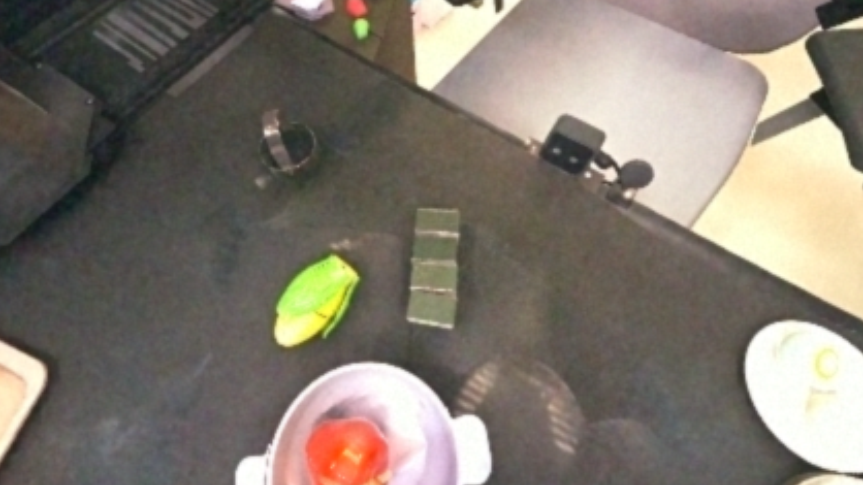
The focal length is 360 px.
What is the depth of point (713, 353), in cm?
29.3
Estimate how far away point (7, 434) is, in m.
0.270
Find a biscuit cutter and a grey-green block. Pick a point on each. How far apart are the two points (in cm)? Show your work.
Biscuit cutter: pixel (275, 135), depth ≈ 31.0 cm
Grey-green block: pixel (420, 279), depth ≈ 28.6 cm
Offset in the image plane ≈ 17.0 cm
Depth offset = 31.0 - 28.6 = 2.4 cm
Distance = √(offset in the image plane² + depth offset²) = √(17.0² + 2.4²) = 17.2 cm
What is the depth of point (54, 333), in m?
0.312
